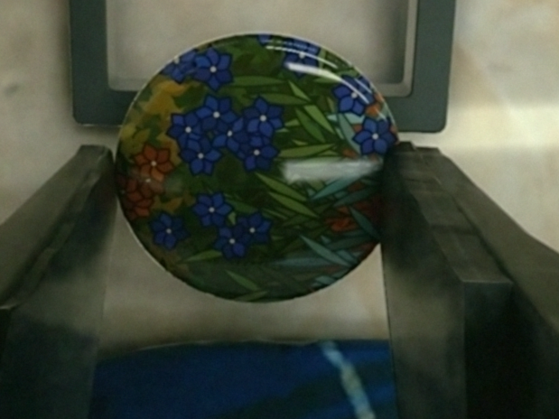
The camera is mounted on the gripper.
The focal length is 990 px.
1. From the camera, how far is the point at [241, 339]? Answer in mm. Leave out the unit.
206
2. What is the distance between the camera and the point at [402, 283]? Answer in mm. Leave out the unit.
133
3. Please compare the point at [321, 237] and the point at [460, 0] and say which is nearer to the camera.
point at [321, 237]
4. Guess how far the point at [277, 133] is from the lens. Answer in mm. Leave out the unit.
144
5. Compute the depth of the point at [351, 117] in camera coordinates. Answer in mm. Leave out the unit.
143
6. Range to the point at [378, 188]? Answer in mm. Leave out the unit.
148
